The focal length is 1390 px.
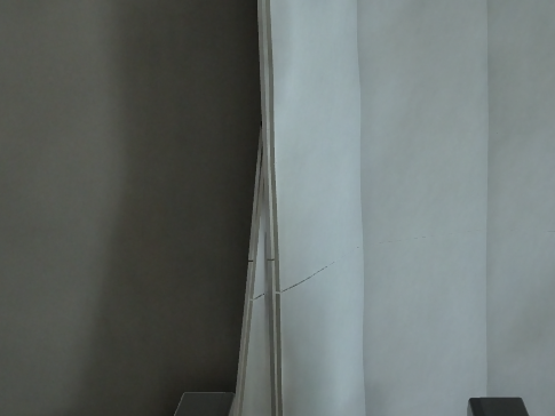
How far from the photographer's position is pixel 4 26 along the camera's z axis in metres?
0.171

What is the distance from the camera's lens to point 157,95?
0.601 ft

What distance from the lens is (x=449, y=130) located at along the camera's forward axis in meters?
0.201

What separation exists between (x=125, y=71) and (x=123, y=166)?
1.2cm

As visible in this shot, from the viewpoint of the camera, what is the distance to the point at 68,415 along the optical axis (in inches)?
7.20

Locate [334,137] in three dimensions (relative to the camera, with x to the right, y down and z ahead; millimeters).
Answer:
(7, -9, 177)

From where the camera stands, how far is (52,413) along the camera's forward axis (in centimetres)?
18.2

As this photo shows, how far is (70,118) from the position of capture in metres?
0.177

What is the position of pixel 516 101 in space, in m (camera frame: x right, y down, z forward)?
(0.036, -0.016, 0.211)

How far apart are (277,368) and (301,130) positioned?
2.8 centimetres

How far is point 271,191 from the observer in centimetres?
15.9

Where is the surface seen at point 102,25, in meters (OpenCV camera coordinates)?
(-0.022, -0.023, 0.178)

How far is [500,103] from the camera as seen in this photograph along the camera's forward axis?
20.9 cm

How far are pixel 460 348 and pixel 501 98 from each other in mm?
38

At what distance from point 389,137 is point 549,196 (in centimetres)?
3.8

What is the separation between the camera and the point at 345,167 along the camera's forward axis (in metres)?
0.182
